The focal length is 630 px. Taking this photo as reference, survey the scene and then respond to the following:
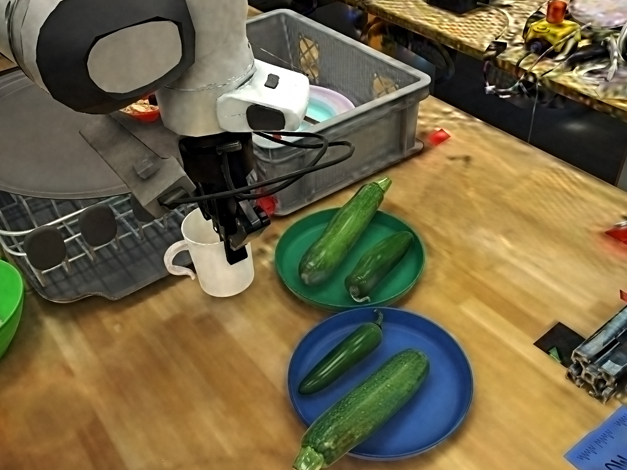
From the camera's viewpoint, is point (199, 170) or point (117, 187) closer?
point (199, 170)

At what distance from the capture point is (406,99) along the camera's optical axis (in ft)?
2.95

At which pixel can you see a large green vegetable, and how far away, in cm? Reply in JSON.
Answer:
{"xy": [367, 197], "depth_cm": 81.3}

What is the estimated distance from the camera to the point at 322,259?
0.74 meters

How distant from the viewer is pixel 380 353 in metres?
0.68

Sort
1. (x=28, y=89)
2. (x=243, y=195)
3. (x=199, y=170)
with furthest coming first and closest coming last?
1. (x=28, y=89)
2. (x=199, y=170)
3. (x=243, y=195)

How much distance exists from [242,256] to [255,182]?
24.4 centimetres

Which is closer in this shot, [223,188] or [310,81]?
[223,188]

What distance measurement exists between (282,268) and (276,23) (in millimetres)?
571

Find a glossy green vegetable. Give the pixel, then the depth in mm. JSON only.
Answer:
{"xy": [368, 333], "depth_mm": 659}

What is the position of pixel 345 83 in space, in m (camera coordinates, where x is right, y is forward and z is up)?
(0.055, 1.076, 0.260)

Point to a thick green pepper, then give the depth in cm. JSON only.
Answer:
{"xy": [376, 262], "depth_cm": 73.7}

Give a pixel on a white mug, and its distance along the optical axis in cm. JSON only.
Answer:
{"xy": [234, 275], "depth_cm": 69.5}

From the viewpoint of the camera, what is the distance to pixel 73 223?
839 mm

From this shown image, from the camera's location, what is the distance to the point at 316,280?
74.3 centimetres

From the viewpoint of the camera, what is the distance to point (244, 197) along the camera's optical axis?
50.6 centimetres

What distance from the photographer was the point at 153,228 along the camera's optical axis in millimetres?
831

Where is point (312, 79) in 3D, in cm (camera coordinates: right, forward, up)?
(-0.1, 115.5, 28.5)

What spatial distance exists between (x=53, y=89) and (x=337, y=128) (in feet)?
1.60

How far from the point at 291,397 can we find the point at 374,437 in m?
0.09

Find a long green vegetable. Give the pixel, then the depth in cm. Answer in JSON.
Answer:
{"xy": [378, 389], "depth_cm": 58.5}

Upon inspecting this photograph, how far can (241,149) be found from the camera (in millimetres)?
560
